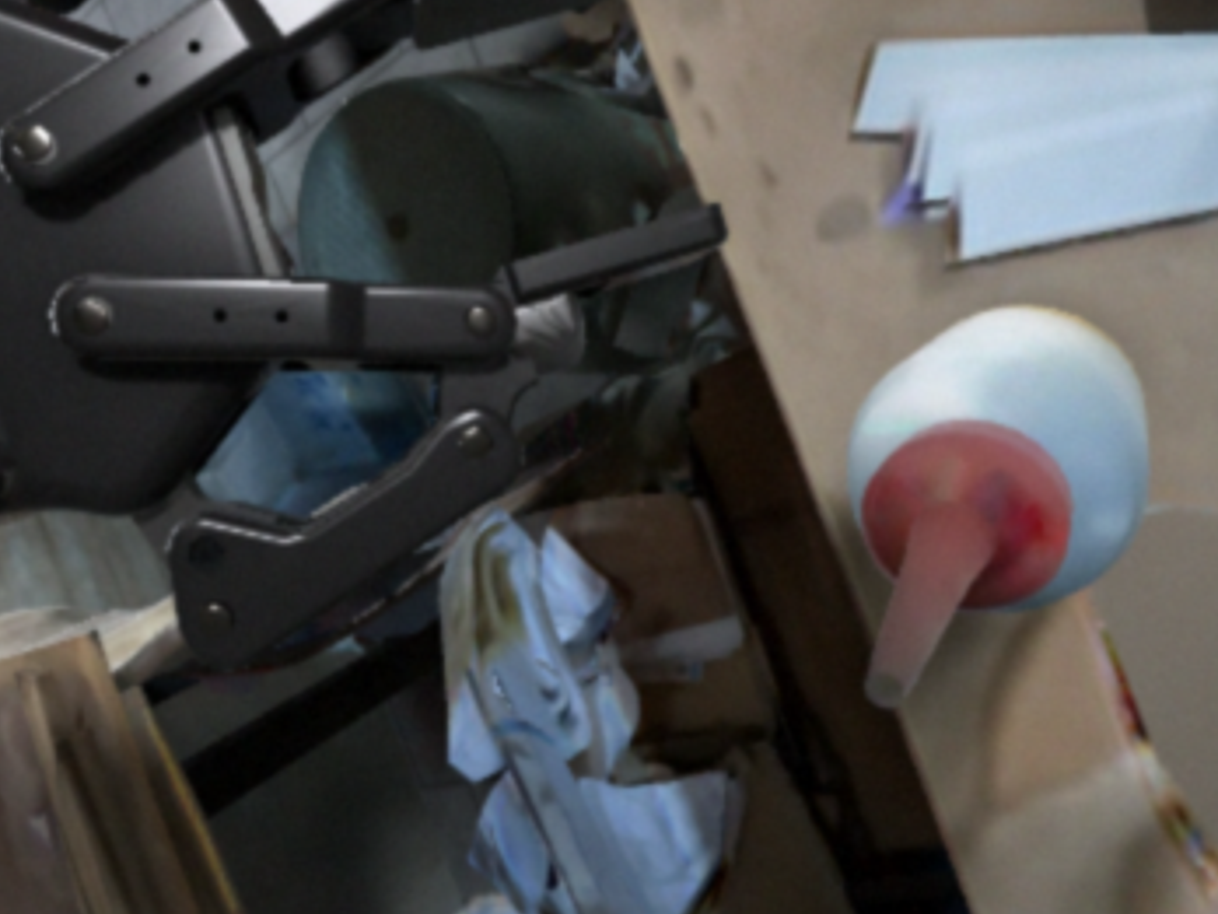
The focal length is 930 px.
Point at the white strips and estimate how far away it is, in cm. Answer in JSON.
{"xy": [999, 106], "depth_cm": 22.3}
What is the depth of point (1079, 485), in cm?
15.8
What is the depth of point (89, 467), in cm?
14.2
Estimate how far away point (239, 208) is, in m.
0.144
